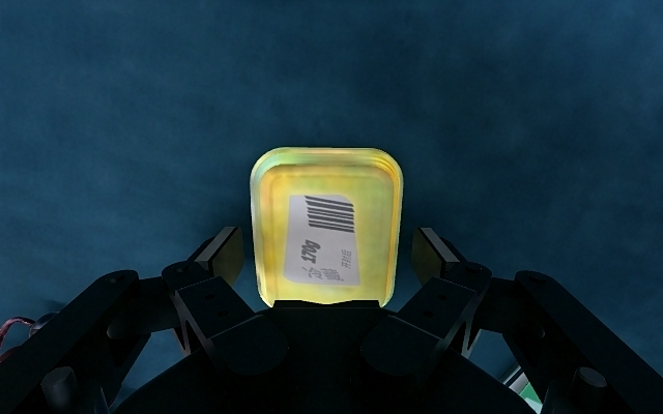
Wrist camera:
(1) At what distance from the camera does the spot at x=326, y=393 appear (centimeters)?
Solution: 5.8
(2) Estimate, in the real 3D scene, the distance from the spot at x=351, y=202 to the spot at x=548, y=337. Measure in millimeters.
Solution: 80
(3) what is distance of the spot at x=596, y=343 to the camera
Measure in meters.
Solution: 0.070
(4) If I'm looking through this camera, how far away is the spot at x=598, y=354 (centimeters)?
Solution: 6.7
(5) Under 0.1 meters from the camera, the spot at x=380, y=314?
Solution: Yes.
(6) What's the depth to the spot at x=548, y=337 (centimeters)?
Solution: 7.9
